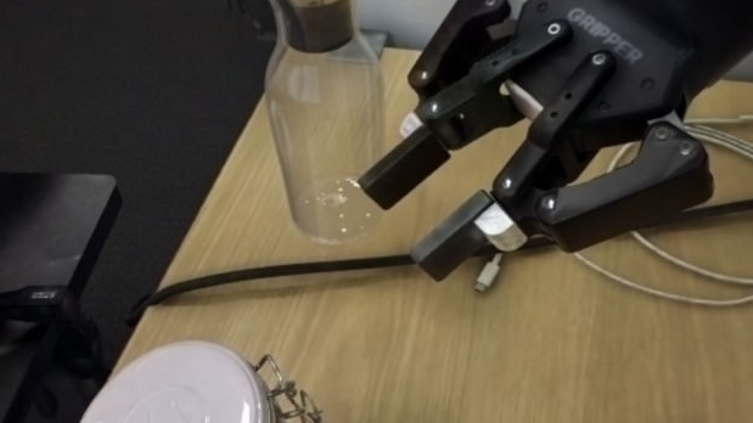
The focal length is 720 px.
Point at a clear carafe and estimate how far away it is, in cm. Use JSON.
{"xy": [348, 97], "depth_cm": 49.4}
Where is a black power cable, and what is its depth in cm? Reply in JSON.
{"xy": [185, 287], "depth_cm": 56.3}
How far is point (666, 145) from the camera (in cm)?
24.3
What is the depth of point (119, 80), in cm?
200.4
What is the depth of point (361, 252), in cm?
60.2
